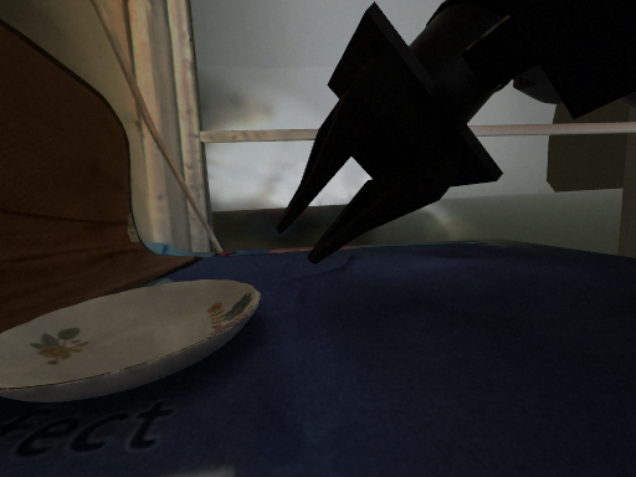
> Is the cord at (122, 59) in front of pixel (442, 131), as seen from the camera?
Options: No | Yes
No
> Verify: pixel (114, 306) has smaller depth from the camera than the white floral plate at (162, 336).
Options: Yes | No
No
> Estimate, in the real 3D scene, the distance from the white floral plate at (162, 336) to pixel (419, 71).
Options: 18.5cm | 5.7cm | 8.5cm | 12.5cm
18.5cm
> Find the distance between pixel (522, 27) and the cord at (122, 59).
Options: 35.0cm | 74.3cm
35.0cm
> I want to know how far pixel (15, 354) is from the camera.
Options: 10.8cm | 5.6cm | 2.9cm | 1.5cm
10.8cm
